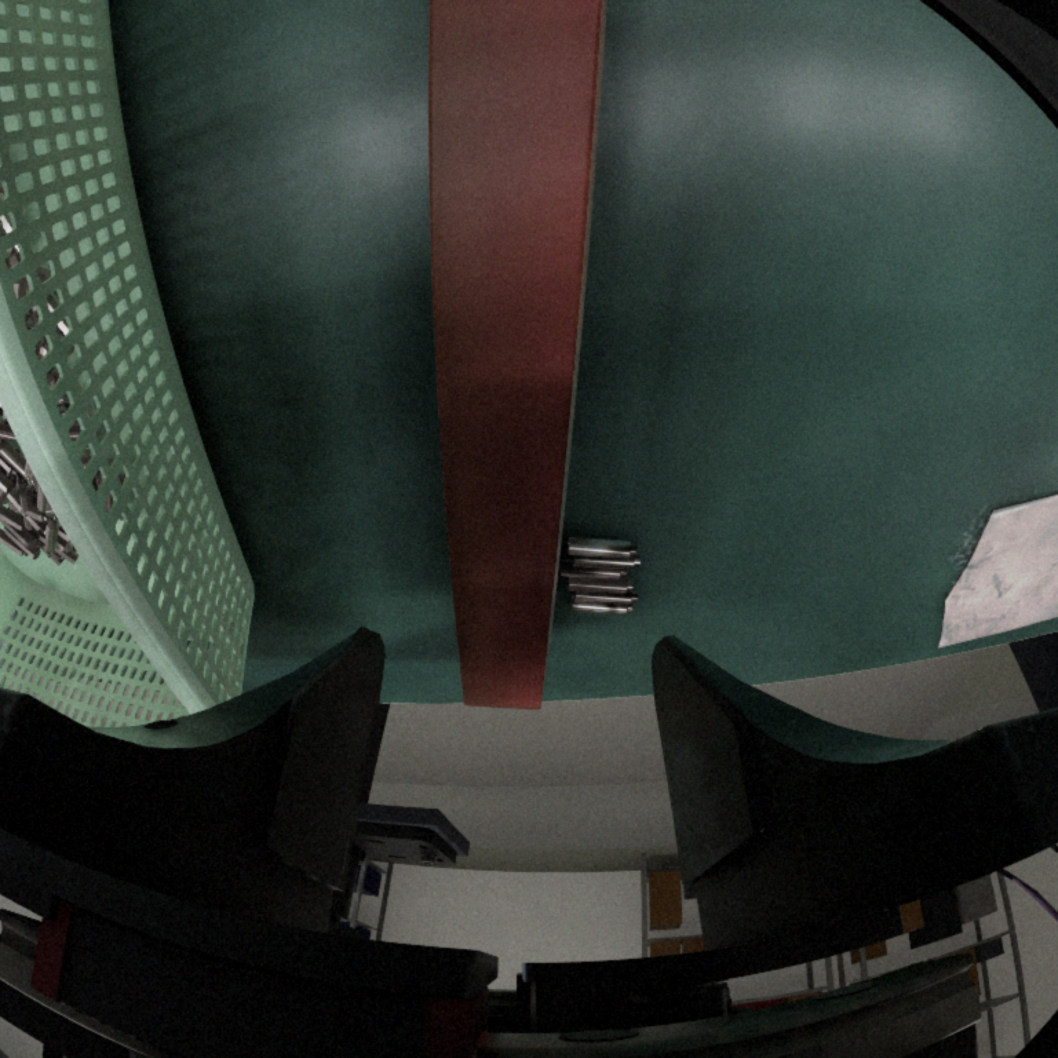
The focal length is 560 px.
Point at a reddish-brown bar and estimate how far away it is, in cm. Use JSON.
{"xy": [504, 123], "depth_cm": 7.0}
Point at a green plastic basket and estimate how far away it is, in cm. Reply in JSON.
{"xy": [138, 400], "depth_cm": 11.0}
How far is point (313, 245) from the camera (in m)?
0.116
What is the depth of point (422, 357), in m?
0.136
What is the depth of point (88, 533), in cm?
7.9
